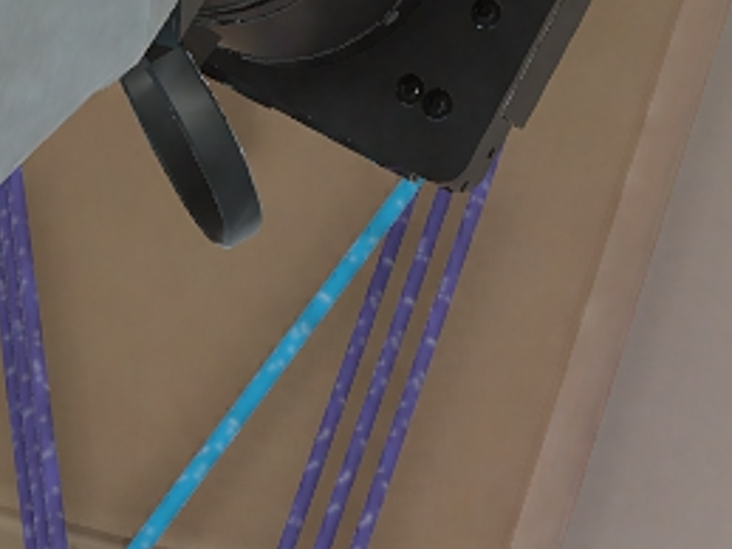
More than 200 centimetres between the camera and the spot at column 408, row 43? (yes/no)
no
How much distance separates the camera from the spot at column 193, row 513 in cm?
approx. 94.2 centimetres
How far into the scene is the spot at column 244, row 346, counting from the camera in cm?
approx. 96.1 centimetres
